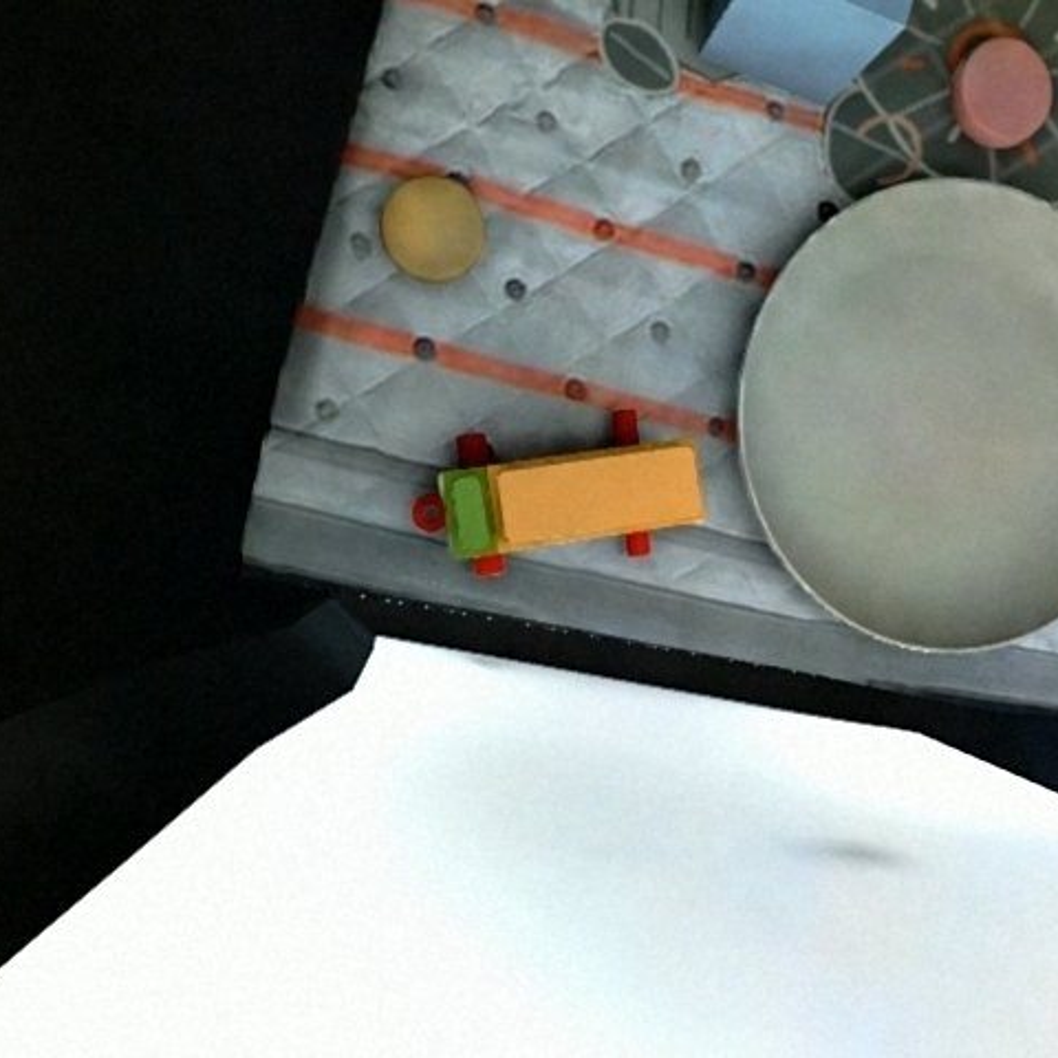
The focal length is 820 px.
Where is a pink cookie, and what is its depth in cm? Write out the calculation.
Location: (986, 95)
Endpoints: (1000, 38), (1000, 147)
Size in pixels = 147 - 38 = 109 px
Actual size ≈ 4.6 cm
Distance = focal length × actual size / size in pixels = 820 × 4.6 / 109 = 34.6 cm
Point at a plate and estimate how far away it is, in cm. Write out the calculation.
Location: (1028, 441)
Endpoints: (951, 179), (951, 651)
Size in pixels = 651 - 179 = 472 px
Actual size ≈ 19.9 cm
Distance = focal length × actual size / size in pixels = 820 × 19.9 / 472 = 34.6 cm
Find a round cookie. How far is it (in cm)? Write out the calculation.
Location: (444, 225)
Endpoints: (379, 230), (487, 230)
Size in pixels = 487 - 379 = 108 px
Actual size ≈ 4.2 cm
Distance = focal length × actual size / size in pixels = 820 × 4.2 / 108 = 31.9 cm
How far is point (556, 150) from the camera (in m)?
0.332
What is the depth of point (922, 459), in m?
0.359
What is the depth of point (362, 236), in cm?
32.1
